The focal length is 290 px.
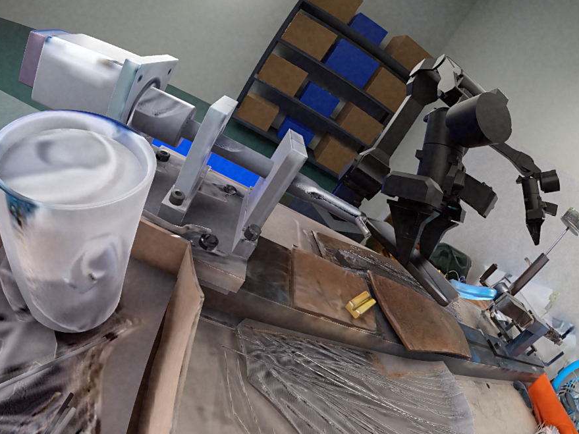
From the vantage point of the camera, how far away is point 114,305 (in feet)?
0.501

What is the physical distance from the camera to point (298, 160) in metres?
0.219

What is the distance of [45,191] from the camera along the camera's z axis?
0.292 ft

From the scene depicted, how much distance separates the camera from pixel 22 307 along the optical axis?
111mm

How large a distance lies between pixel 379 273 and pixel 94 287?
0.445 m

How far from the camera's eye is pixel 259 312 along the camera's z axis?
0.277 meters

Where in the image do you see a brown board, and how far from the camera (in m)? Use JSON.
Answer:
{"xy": [422, 325], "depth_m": 0.362}

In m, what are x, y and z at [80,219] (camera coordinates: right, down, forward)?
(-0.075, 0.000, 0.085)

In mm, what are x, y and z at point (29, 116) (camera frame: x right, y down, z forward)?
(-131, -52, 98)

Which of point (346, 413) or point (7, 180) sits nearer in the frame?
point (7, 180)

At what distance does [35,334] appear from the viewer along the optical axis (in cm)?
11.9

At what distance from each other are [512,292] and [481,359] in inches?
9.52

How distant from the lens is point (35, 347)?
0.376ft

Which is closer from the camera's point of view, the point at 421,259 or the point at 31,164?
the point at 31,164

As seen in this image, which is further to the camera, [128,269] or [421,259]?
[421,259]

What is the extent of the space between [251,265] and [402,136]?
0.447m

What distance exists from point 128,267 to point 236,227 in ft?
0.359

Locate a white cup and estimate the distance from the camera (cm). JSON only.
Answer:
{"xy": [62, 171], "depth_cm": 10.2}

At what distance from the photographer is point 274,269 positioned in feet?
1.010
